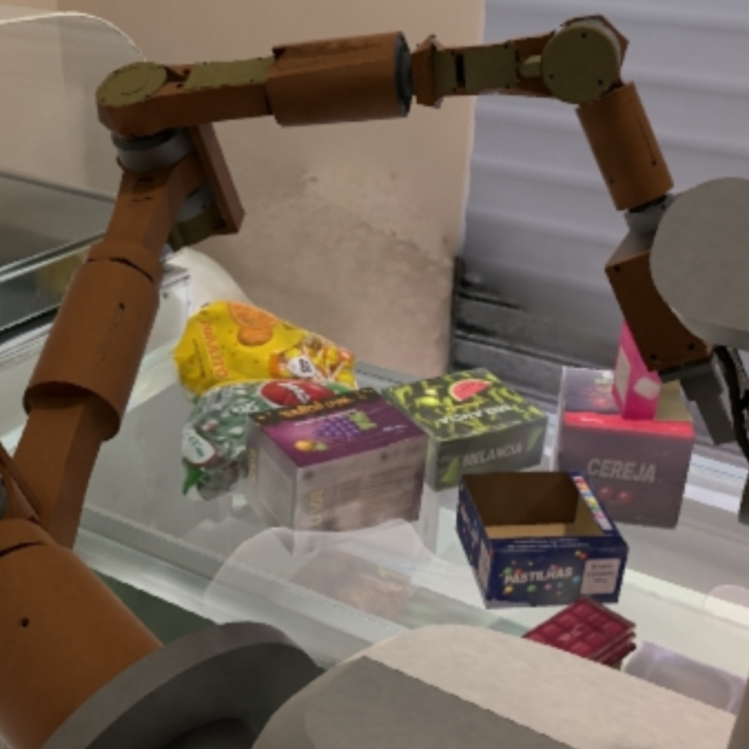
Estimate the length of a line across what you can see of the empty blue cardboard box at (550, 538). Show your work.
Physical size ≈ 14.5 cm
Endpoints: (461, 541), (622, 536)
Size in the image = √((622 - 461)² + (541 - 536)²) = 161 px
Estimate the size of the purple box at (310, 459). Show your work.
Physical size ≈ 16.7 cm
Endpoints: (248, 459), (424, 459)
Size in the image = 424 - 248 = 176 px
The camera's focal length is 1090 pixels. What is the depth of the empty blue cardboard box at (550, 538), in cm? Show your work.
Depth = focal length × physical size / size in the image = 1090 × 14.5 / 161 = 98.2 cm
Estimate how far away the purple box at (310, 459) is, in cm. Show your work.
Depth = focal length × physical size / size in the image = 1090 × 16.7 / 176 = 103.4 cm
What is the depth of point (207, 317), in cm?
118.9
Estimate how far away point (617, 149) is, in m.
0.762
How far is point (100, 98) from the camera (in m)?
0.824
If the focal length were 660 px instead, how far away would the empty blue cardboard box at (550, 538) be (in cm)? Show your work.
Depth = focal length × physical size / size in the image = 660 × 14.5 / 161 = 59.4 cm
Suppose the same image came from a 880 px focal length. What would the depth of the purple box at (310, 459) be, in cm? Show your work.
Depth = focal length × physical size / size in the image = 880 × 16.7 / 176 = 83.5 cm
